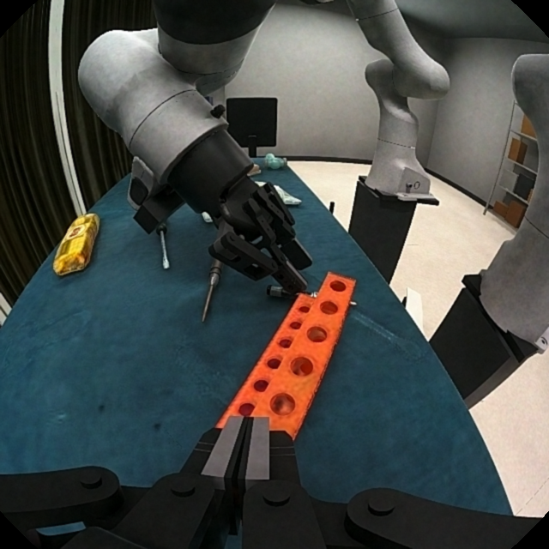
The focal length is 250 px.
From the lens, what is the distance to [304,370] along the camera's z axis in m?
0.217

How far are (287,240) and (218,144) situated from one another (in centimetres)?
13.0

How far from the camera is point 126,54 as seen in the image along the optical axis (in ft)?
0.427

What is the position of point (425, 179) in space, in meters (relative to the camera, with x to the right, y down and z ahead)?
(0.431, -0.270, 0.585)

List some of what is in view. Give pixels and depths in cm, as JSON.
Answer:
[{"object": "orange rack", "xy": [283, 383], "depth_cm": 12.4}, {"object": "yellow biscuit pack", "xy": [81, 244], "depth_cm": 32.0}]

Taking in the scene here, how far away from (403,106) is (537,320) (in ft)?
1.909

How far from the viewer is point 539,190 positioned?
170 mm

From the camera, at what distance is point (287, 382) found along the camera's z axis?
0.125m

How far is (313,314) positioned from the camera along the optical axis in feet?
0.539

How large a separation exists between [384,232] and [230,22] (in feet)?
2.181

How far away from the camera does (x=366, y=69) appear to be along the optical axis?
1.620 ft

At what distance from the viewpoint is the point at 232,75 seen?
20.8cm

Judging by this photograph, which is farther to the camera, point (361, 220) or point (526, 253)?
point (361, 220)

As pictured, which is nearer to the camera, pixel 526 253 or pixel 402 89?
pixel 526 253

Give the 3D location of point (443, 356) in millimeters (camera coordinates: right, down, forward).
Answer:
(302, 147, 361)

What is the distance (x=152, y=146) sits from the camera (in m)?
0.169

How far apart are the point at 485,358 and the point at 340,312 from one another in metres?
0.297

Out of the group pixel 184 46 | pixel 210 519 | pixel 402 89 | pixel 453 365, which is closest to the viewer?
pixel 210 519
